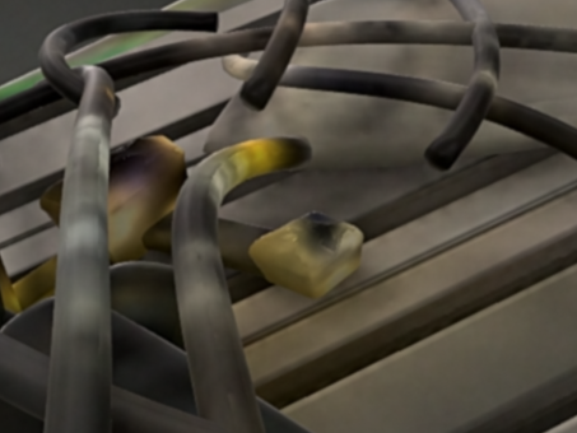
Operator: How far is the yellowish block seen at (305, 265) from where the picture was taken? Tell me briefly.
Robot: That's 19.4 cm.
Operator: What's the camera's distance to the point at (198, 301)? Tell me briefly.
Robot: I'd estimate 9.0 cm.
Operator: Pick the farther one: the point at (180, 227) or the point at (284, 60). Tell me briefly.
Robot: The point at (284, 60), by depth.
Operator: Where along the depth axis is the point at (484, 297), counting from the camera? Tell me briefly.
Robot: The depth is 20.6 cm.
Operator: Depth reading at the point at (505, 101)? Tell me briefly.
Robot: 17.4 cm from the camera.
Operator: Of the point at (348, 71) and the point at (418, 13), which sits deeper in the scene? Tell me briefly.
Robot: The point at (418, 13) is the farther one.
